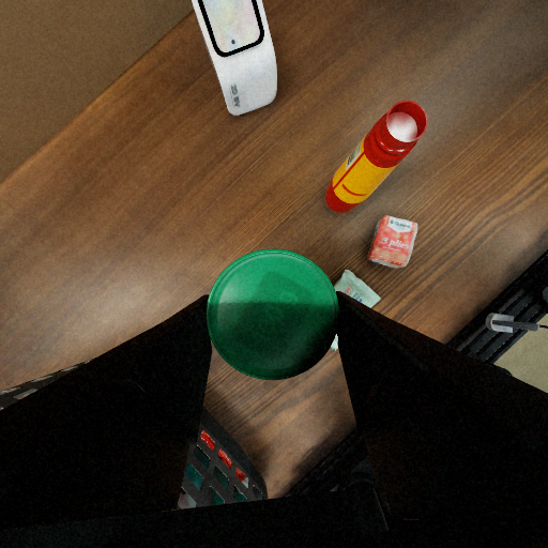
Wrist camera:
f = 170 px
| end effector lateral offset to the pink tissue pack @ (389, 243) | 19.0 cm to the right |
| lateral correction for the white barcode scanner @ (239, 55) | 4.0 cm to the left |
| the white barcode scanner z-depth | 23.4 cm |
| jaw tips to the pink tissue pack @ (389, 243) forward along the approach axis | 16.8 cm |
